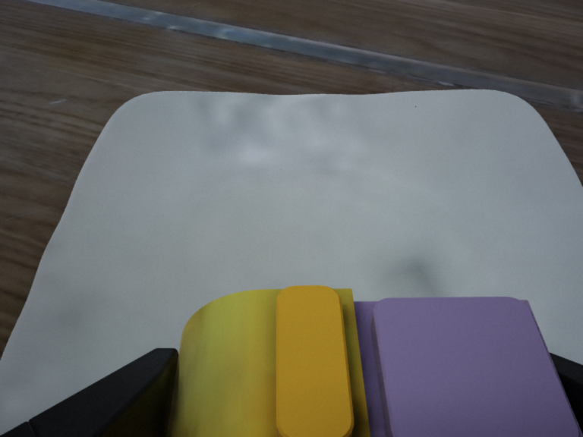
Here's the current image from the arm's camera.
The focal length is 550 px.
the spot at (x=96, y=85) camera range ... 0.318 meters
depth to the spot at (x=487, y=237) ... 0.223 meters
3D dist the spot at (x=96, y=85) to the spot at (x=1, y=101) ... 0.052 meters
